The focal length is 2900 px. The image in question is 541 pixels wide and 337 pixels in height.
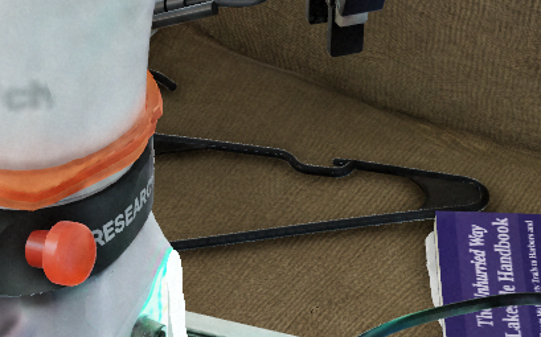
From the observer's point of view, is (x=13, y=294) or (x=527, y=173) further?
(x=527, y=173)

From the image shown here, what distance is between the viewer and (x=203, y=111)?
2048 mm

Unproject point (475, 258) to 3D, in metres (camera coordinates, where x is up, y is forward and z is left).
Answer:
(-0.059, 1.897, -0.134)

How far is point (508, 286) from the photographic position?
1.872 meters

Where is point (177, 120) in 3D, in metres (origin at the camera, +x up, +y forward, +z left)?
(0.034, 2.042, 0.065)

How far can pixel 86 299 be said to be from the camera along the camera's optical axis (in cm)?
124.3

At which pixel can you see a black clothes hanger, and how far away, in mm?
[468,196], 1964 mm

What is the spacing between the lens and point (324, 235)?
1.927m

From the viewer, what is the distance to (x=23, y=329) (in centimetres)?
122.7

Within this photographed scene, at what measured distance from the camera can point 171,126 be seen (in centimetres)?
203.7

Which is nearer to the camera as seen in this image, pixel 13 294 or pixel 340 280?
pixel 13 294

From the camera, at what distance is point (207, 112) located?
2.045 meters

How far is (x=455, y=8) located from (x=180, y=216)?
240 millimetres

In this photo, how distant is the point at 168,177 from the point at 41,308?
749 millimetres

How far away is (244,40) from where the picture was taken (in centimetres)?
210.5

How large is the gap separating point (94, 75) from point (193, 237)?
0.739m

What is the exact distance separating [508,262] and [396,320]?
63.2cm
